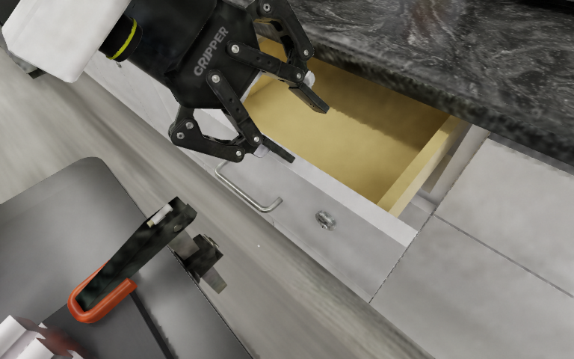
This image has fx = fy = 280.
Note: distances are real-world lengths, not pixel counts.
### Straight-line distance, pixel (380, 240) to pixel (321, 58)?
approx. 24.0 centimetres

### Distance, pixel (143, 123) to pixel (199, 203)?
approx. 68.8 centimetres

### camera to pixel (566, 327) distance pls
approx. 37.9 centimetres

